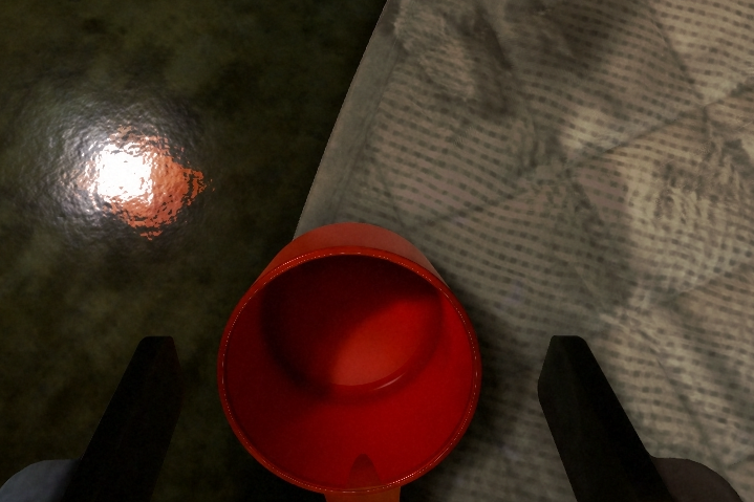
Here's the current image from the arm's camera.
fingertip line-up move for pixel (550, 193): 2.2in to the right, 0.8in up
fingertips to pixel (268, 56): 3.6in
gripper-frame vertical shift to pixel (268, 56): 2.0in up
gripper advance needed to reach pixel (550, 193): 1.3in
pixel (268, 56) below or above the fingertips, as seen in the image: above
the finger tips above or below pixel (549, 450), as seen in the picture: above
